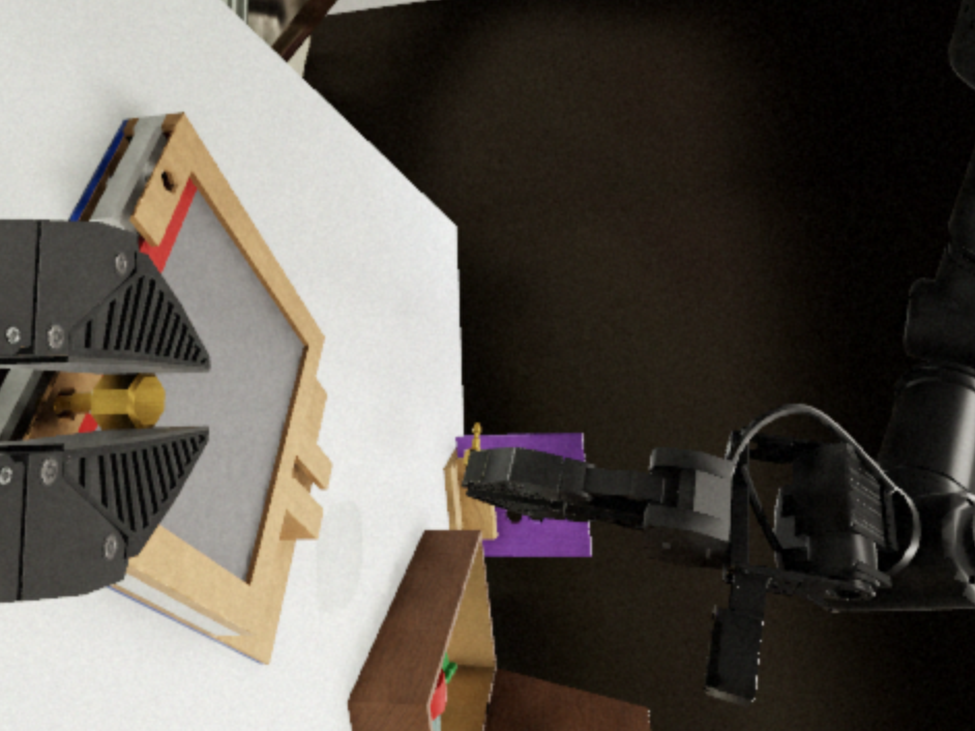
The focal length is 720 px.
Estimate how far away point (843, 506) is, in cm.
47.1
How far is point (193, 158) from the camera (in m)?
0.27
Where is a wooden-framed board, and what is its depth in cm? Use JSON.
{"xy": [179, 585], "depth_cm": 24.2}
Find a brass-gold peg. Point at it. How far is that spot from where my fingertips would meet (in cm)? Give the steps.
Where the fingertips would meet: pixel (158, 400), depth ≈ 19.6 cm
Brass-gold peg: pixel (131, 390), depth ≈ 18.7 cm
Forward = object depth - fingertip depth = 18.7 - 19.6 = -0.9 cm
Right of the fingertips ≈ -0.3 cm
Down from the fingertips ≈ -0.4 cm
Straight-line distance = sqrt(forward^2 + right^2 + down^2) = sqrt((-0.9)^2 + (-0.3)^2 + (-0.4)^2) = 1.0 cm
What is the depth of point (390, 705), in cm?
43.0
